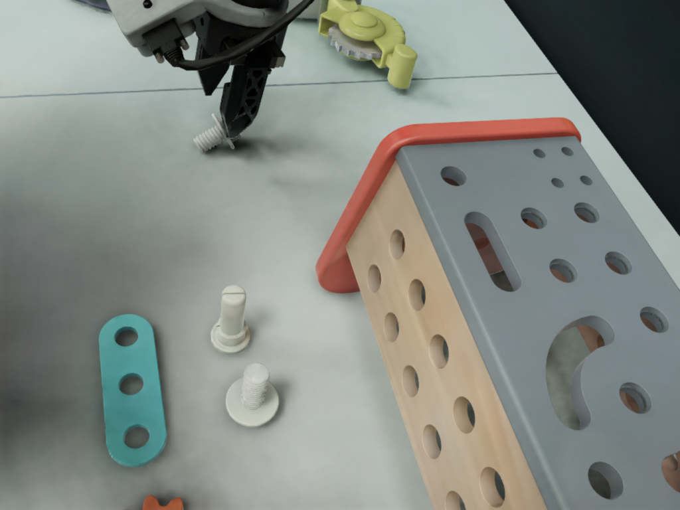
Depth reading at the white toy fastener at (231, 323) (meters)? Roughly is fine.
0.40 meters

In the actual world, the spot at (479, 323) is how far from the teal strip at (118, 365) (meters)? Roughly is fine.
0.24 meters

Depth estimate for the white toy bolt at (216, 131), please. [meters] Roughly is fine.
0.52 meters

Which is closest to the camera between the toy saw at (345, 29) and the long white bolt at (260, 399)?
The long white bolt

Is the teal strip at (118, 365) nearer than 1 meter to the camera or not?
Yep

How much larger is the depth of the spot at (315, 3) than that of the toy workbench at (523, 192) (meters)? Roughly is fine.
0.32 meters

